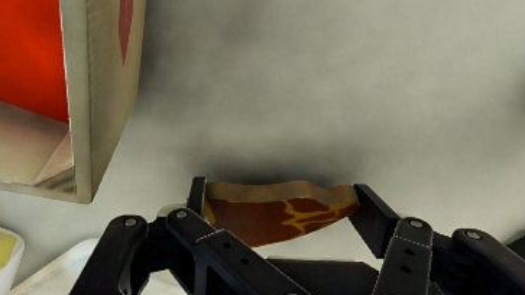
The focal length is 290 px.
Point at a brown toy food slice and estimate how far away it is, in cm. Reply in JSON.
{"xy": [258, 214], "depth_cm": 15.9}
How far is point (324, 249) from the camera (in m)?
0.227
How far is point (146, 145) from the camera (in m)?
0.156
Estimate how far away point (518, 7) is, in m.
0.113
